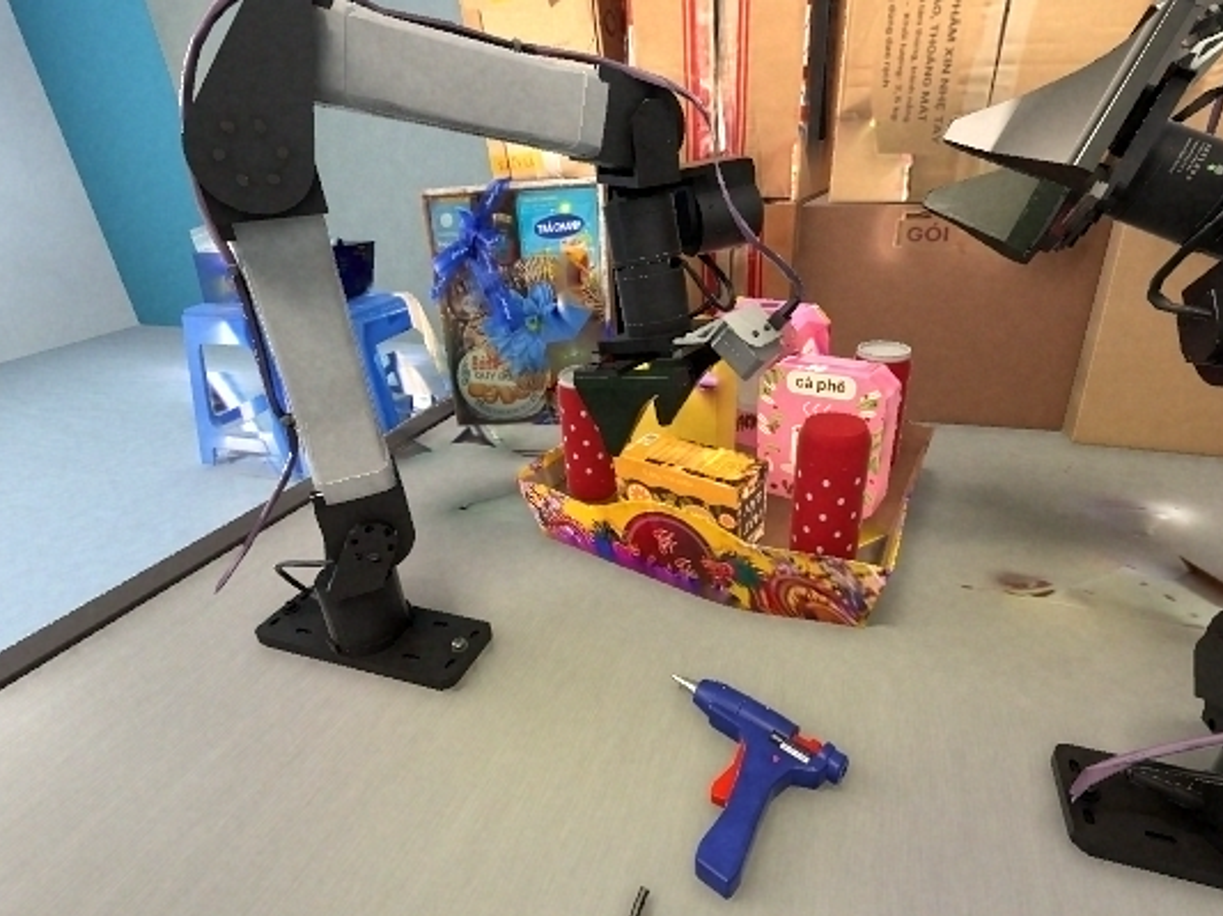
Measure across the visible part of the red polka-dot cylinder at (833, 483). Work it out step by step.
True size: about 5.6 cm
Endpoints: (794, 479), (865, 488)
Size in the image = sqrt((865 - 794)^2 + (488 - 479)^2) = 72 px
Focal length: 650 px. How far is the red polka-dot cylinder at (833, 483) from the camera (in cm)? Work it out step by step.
Distance from the camera = focal length * true size / size in the image = 650 * 5.6 / 72 = 50.6 cm
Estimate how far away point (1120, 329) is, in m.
0.759
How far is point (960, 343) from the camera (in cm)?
84.9
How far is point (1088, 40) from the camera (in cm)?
69.0
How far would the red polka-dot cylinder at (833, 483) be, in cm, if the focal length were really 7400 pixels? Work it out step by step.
Distance from the camera = focal length * true size / size in the image = 7400 * 5.6 / 72 = 575.6 cm
